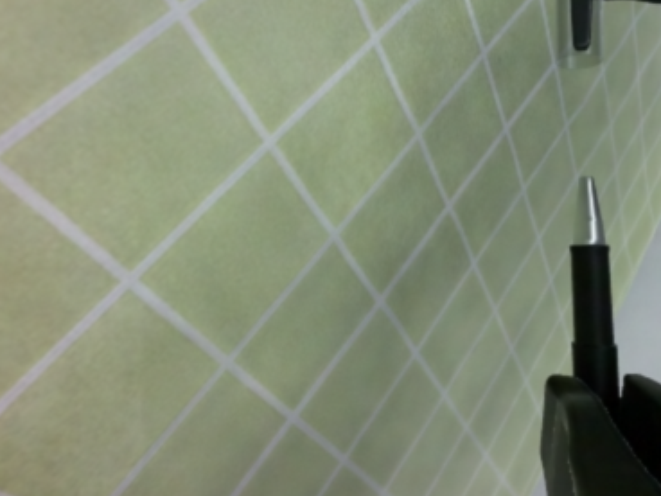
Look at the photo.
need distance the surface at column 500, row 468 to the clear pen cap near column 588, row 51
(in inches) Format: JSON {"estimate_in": 11.0}
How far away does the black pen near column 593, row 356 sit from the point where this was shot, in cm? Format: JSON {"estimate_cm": 10.8}
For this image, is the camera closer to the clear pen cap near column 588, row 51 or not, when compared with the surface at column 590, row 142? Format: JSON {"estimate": true}
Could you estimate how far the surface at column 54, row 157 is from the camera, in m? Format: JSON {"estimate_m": 0.107}
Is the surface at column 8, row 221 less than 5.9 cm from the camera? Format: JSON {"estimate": false}
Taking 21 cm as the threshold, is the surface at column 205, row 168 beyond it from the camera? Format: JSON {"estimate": false}
